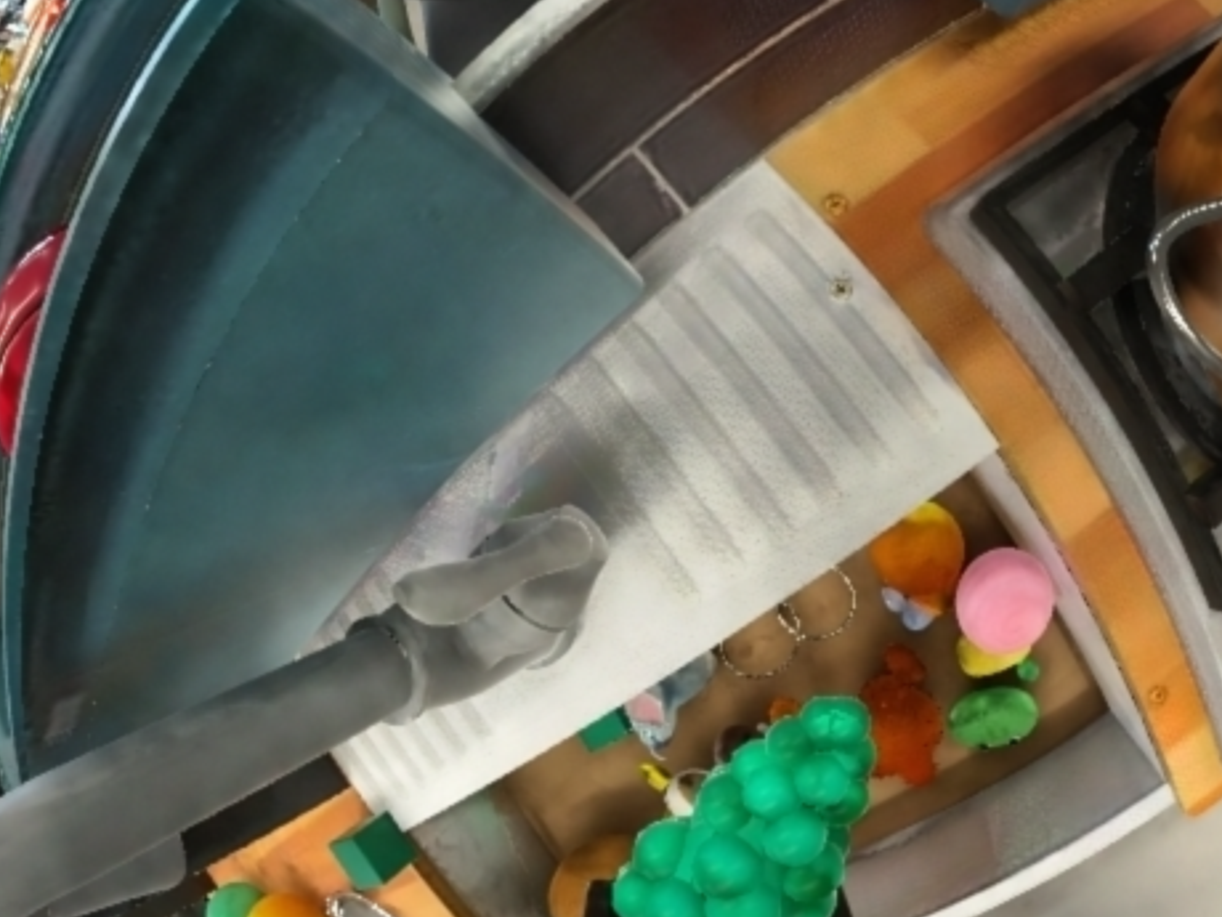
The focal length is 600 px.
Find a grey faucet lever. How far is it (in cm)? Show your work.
Pixel: (519, 615)
Endpoints: (484, 540), (538, 645)
Apparent size = sqrt((538 - 484)^2 + (645 - 540)^2) = 118 px
Physical size ≈ 3.0 cm
Depth = focal length * physical size / apparent size = 600 * 3.0 / 118 = 15.3 cm
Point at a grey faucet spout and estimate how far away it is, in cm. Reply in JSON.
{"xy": [333, 695], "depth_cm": 11.7}
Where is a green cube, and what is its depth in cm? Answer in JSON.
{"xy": [367, 851], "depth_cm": 24.0}
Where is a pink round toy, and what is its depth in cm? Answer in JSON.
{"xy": [1016, 594], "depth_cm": 19.6}
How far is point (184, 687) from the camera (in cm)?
12.4
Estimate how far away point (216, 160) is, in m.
0.032
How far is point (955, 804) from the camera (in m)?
0.258
